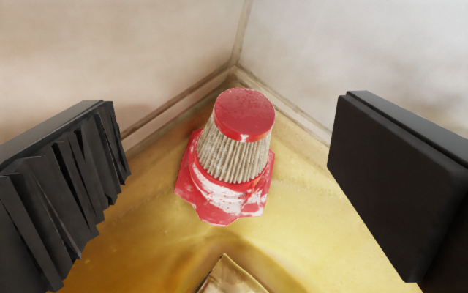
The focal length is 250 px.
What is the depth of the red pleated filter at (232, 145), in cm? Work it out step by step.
Real size ≈ 12.9 cm
Edges: (212, 225), (248, 88)
Apparent size = sqrt((248 - 212)^2 + (225 - 88)^2) = 142 px
Depth = focal length * real size / apparent size = 250 * 12.9 / 142 = 22.7 cm
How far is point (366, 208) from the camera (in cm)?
6.4
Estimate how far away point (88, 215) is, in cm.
6.2
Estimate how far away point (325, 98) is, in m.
0.248
